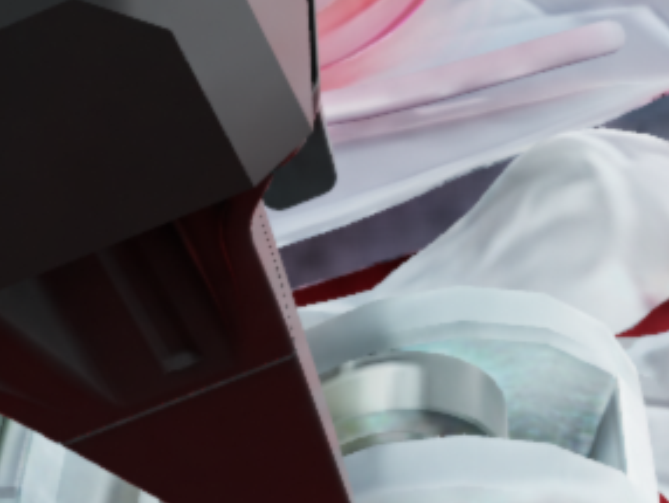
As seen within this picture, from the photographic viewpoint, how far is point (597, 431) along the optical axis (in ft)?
1.144

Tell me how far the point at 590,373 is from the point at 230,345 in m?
0.094

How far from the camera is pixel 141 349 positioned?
0.862 feet

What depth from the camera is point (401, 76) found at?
455 millimetres

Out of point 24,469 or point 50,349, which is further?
point 24,469

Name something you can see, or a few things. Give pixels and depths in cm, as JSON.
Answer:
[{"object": "pale pink rod", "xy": [340, 113], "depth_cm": 45.0}]

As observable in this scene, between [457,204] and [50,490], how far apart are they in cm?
13.4

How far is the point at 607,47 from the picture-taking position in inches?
18.11

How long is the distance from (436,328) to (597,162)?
0.240ft

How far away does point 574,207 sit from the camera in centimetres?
39.9

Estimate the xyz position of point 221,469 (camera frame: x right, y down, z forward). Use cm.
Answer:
(-1.3, 2.4, 27.6)

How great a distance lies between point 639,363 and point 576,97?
0.237ft

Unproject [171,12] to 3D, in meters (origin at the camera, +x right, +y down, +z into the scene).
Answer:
(-0.013, -0.019, 0.200)

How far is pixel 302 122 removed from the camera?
210 millimetres

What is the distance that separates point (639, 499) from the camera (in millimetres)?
323

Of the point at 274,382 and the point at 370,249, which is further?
the point at 370,249

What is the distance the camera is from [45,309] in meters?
0.259

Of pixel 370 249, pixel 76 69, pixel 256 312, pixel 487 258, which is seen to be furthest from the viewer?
pixel 370 249
